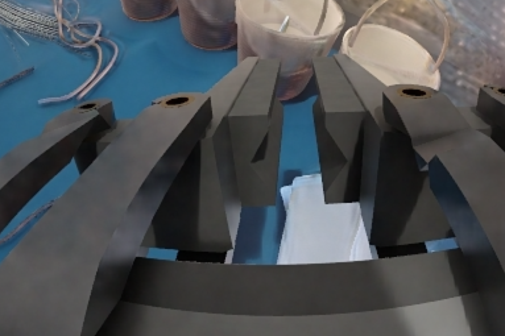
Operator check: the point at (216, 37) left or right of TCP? left
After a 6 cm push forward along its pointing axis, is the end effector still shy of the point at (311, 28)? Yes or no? Yes
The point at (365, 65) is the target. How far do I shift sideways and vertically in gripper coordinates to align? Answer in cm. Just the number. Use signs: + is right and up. [5, -2]
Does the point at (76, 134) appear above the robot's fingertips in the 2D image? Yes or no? No
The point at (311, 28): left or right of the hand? right
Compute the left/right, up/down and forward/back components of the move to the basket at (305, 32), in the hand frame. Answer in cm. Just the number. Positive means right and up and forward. [1, 0, 15]
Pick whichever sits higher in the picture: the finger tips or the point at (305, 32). The point at (305, 32)
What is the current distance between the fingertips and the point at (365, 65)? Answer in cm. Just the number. 14
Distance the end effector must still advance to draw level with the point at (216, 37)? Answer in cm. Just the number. 14
